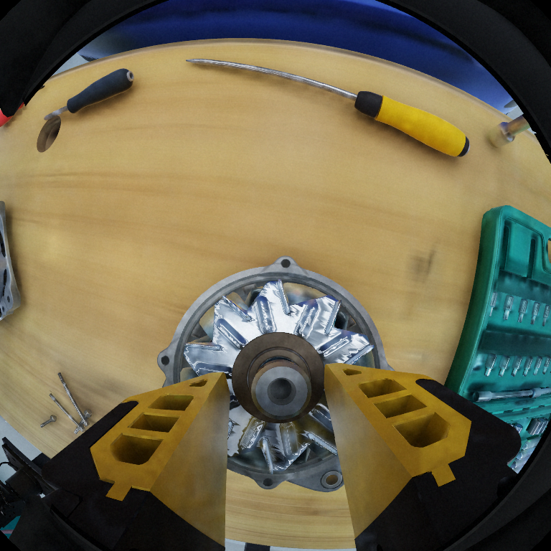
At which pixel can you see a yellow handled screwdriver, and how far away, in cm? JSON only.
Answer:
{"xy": [427, 129], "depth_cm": 15.6}

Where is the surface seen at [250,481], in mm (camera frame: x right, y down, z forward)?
(-27, 220, 213)

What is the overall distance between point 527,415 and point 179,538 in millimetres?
353

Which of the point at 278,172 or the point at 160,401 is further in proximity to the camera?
the point at 278,172

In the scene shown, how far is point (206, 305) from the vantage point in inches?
6.28

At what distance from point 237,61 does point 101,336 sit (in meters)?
0.297

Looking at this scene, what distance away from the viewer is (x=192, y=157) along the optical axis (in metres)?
0.193

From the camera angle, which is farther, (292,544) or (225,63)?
(292,544)

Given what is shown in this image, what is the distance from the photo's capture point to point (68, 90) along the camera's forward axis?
19.5cm

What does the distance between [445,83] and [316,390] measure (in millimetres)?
300

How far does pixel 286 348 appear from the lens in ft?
0.328

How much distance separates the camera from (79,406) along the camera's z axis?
0.725ft

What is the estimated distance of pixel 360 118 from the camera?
0.600 ft

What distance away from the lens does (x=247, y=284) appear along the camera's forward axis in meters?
0.167

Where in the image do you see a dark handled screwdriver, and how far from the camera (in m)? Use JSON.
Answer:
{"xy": [120, 84], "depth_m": 0.171}

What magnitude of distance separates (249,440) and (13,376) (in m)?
0.430

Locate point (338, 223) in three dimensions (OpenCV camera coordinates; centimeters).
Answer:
(4.8, -4.0, 19.1)

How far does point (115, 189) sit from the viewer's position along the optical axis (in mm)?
199

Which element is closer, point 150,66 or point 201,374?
point 201,374

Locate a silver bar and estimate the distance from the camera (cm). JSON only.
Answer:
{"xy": [486, 394], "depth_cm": 16.4}
